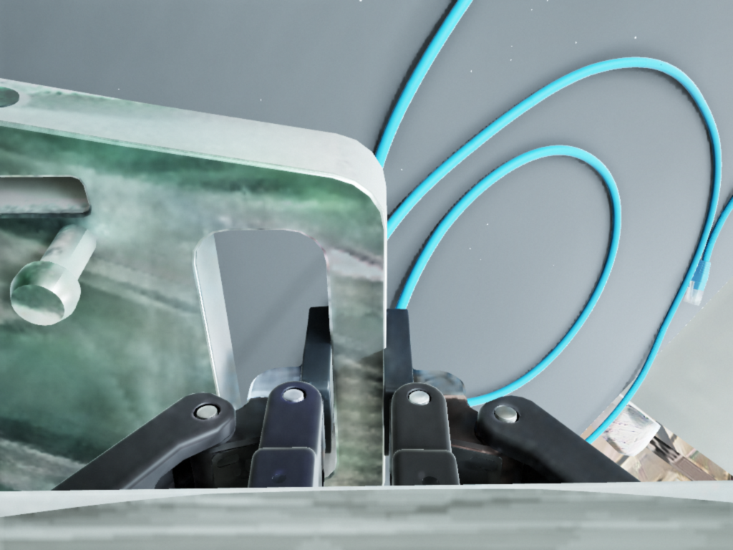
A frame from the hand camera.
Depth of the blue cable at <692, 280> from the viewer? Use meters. Judging by eye, the blue cable at <692, 280> is 0.643 m from the camera.
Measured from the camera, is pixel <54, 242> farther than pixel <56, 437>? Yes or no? No.
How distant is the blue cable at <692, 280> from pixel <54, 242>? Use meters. A string stretched from pixel <54, 242> to the blue cable at <692, 280> would measure 0.607 m.
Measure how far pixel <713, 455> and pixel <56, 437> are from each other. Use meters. Measured point to point, pixel <713, 455> and pixel <56, 437> are 0.897 m apart.
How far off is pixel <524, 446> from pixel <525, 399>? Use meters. Going straight from pixel <525, 399> to pixel <524, 446> covers 0.014 m.
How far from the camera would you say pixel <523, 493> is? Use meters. The estimated depth of pixel <523, 493> from the camera is 0.019 m.
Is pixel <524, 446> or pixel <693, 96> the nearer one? Pixel <524, 446> and pixel <693, 96> differ in depth, and the closer of them is pixel <524, 446>.
